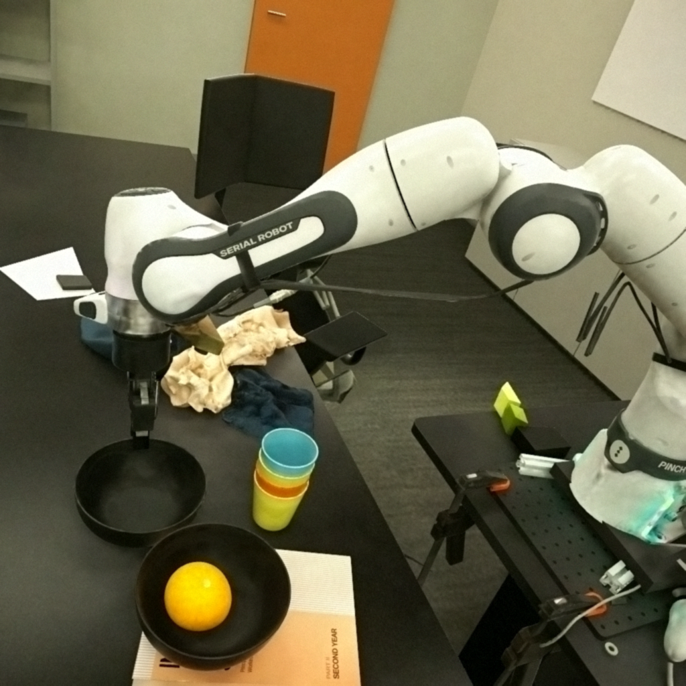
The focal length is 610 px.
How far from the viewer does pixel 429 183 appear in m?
0.649

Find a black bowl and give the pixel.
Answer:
(161,482)

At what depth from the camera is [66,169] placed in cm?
177.4

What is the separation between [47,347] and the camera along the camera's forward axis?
43.31 inches

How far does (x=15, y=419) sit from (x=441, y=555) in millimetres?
1343

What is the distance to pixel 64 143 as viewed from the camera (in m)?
1.938

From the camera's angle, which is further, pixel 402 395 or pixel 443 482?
pixel 402 395

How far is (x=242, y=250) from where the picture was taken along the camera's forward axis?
64.7 cm

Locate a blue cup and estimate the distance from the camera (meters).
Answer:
(279, 455), 0.878 meters

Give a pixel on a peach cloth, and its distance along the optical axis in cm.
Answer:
(254,340), 116.4 cm

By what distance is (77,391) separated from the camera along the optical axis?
102.5 centimetres

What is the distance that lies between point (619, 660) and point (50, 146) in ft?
6.408

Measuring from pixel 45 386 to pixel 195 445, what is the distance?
10.73 inches

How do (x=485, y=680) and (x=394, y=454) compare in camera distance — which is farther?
(x=394, y=454)

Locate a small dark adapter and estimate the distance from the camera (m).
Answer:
[74, 283], 1.266 m

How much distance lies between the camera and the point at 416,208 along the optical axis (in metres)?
0.664

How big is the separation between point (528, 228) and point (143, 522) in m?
0.625

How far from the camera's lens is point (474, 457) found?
41.33 inches

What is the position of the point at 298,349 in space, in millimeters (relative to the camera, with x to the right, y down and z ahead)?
(-130, 19, 1783)

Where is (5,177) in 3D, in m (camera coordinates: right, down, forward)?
(-0.900, -0.442, 1.632)

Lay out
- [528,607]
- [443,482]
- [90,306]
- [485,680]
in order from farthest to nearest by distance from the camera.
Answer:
[443,482] > [485,680] > [528,607] > [90,306]
